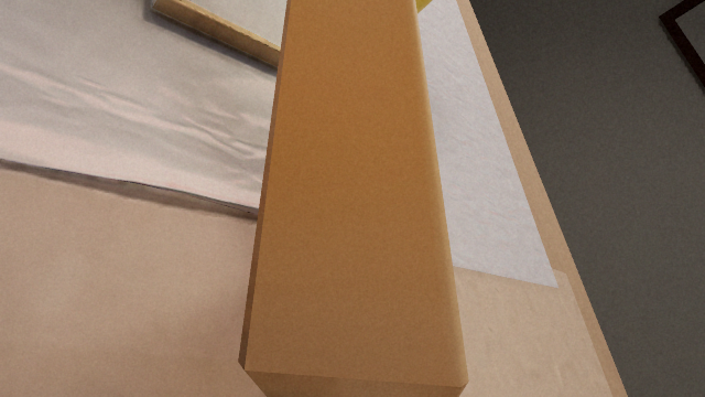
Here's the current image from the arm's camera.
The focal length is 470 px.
Operator: Estimate the camera's range to pixel (x=595, y=253).
Robot: 176 centimeters
Operator: For pixel (x=572, y=204) and pixel (x=635, y=345), whose distance to the camera is larger?
Robot: pixel (x=572, y=204)
Operator: pixel (x=625, y=213) further than 270 centimeters from cam
(Y/N)
Robot: N
Operator: How far off is pixel (x=619, y=296) from whoever took this picture?
Robot: 166 centimeters
Operator: What distance separates pixel (x=620, y=147) from the camera?
Robot: 178 centimeters
Operator: what depth is pixel (x=660, y=200) at
Robot: 164 centimeters
